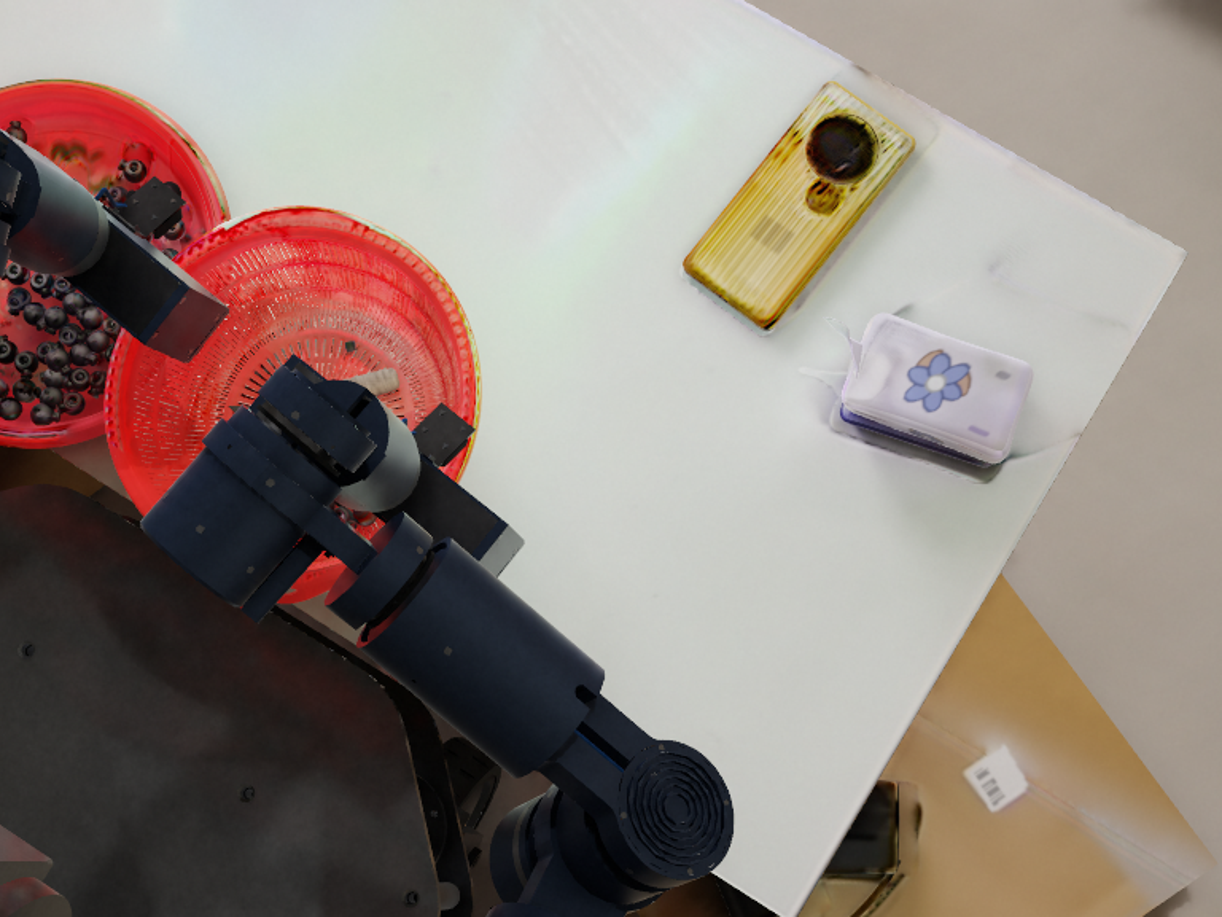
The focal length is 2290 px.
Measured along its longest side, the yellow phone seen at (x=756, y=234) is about 0.16 m.
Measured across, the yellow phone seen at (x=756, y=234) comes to 0.08 m.
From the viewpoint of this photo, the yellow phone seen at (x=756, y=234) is 1.53 m away.
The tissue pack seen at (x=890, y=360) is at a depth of 1.47 m.
